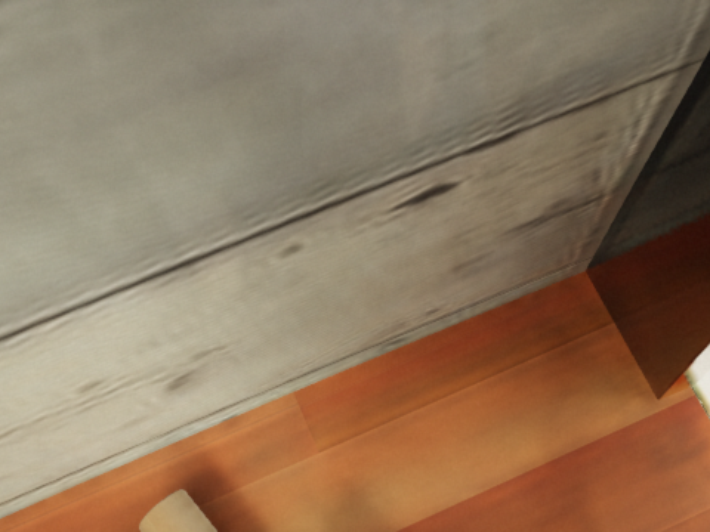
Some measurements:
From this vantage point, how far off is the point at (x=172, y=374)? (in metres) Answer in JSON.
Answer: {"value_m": 0.229}
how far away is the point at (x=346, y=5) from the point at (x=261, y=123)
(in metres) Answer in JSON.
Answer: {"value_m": 0.025}
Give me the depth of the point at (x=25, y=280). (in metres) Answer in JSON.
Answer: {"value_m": 0.156}
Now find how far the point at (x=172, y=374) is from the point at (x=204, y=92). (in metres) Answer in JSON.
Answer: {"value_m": 0.113}
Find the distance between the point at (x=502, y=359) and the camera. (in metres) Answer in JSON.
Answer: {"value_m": 0.291}
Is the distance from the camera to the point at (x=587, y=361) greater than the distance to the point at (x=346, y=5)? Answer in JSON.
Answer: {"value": true}
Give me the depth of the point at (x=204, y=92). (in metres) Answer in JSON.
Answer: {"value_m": 0.130}
